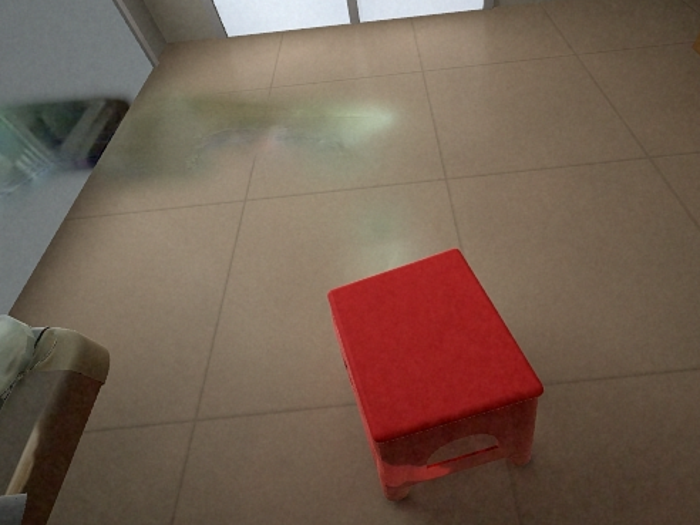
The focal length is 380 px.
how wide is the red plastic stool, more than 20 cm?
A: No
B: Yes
B

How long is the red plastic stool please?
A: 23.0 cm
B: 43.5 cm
B

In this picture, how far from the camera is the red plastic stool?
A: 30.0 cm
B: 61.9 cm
B

